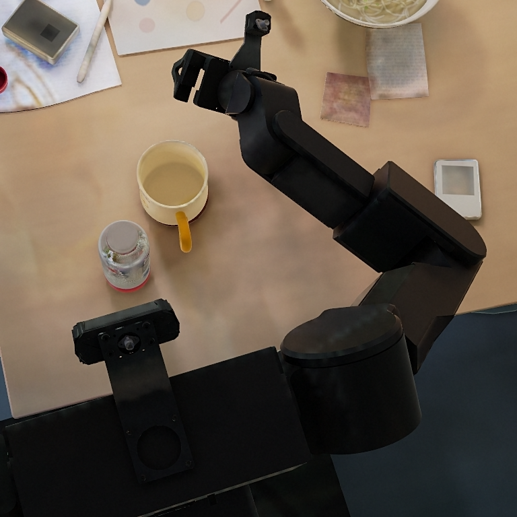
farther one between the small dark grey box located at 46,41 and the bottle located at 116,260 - the small dark grey box
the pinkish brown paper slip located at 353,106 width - 0.07 m
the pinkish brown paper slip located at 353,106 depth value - 1.60 m
